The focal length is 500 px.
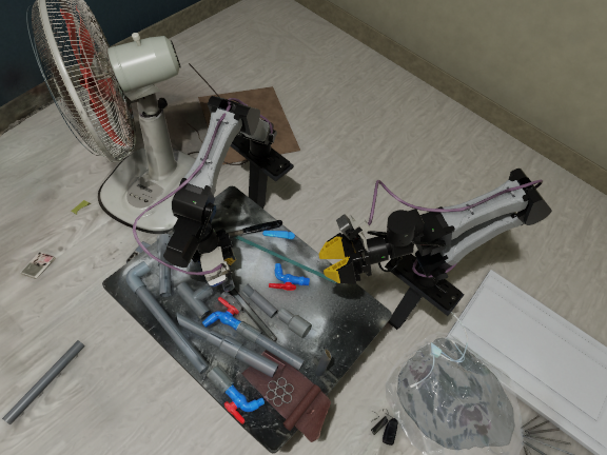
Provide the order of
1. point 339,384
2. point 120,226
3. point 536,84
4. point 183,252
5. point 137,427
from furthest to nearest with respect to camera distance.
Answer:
point 536,84 → point 120,226 → point 339,384 → point 137,427 → point 183,252

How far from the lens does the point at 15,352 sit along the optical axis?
4.649 ft

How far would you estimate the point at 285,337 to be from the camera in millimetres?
1240

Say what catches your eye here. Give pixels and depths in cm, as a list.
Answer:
- blue tap [230, 390]: 112.9 cm
- clear plastic bag [457, 407]: 136.6 cm
- brown sheet [300, 391]: 116.9 cm
- thin gray pipe [18, 411]: 131.3 cm
- standing fan [138, 191]: 169.5 cm

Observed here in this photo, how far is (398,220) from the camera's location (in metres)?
1.016

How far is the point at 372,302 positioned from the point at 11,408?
1.000 metres

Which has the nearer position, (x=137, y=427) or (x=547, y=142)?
(x=137, y=427)

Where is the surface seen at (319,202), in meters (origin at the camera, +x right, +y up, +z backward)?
(0.060, 0.091, -1.828)

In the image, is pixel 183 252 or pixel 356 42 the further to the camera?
pixel 356 42

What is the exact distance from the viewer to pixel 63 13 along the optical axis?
1.139 meters

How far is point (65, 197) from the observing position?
171.7cm

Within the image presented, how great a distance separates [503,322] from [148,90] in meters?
1.284

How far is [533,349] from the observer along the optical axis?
1.567m

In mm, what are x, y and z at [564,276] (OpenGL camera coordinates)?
(930, -175, -1772)

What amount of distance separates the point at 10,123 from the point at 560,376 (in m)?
2.065

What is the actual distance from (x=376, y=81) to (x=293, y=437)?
1.545m

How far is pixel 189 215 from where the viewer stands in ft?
3.405

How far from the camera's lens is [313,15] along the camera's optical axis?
96.66 inches
